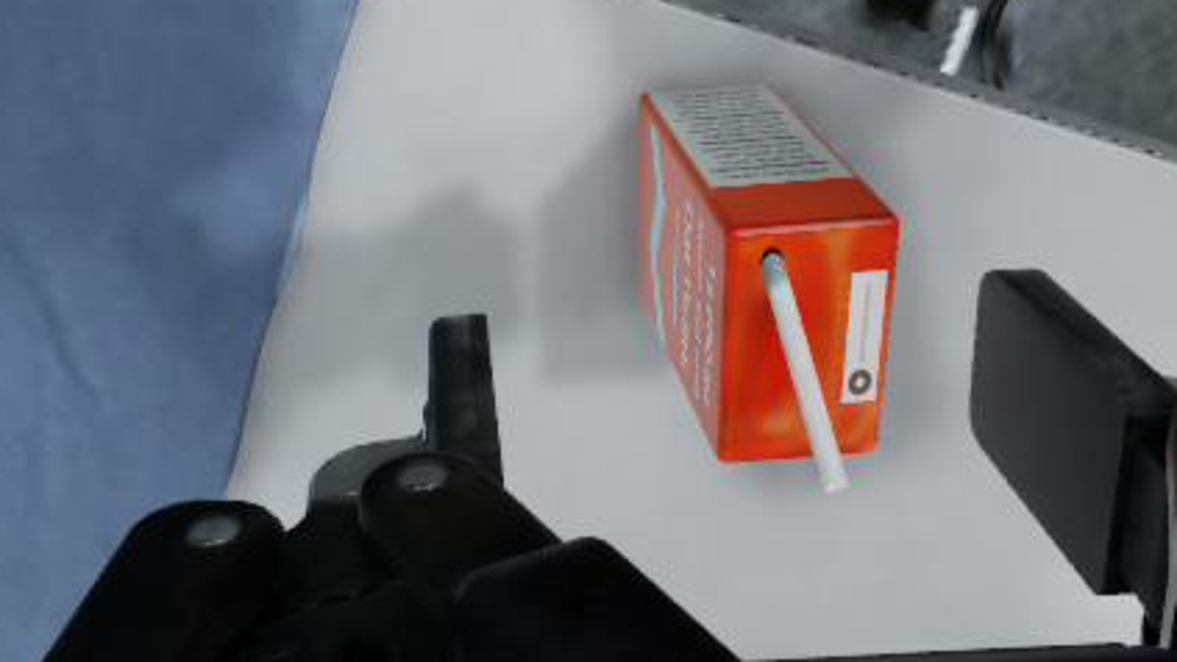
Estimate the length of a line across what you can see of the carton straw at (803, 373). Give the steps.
True size: about 4.4 cm
Edges: (770, 256), (836, 489)
Size in pixels = sqrt((836 - 770)^2 + (489 - 256)^2) = 242 px
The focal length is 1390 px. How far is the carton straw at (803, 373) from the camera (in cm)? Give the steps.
Distance from the camera = focal length * true size / size in pixels = 1390 * 4.4 / 242 = 25.3 cm
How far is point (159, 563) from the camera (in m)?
0.115
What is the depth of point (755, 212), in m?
0.254
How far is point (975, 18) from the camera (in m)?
0.963
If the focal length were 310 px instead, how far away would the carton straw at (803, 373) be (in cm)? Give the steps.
Distance from the camera = focal length * true size / size in pixels = 310 * 4.4 / 242 = 5.6 cm
